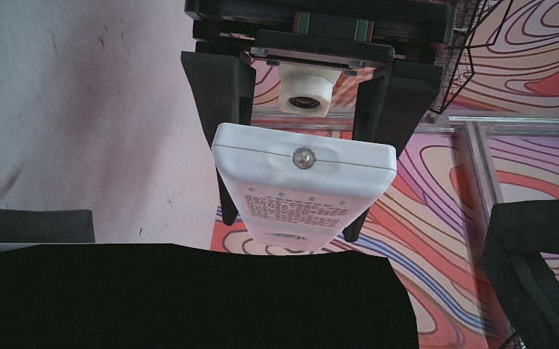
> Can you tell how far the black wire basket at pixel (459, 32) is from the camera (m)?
0.494 m
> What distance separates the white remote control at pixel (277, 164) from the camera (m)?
0.114 m
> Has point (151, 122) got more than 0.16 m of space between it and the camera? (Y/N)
Y
